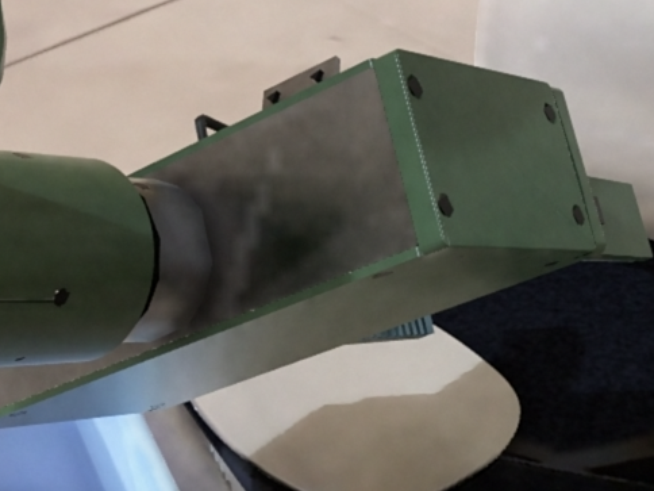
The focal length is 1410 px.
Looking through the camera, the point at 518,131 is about 31.6 cm away.
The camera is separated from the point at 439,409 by 53.9 cm.
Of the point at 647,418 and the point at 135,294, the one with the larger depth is the point at 647,418.
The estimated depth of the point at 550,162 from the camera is 32.3 cm.
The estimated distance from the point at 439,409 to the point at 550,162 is 23.1 cm.
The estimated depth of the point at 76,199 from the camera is 28.5 cm.
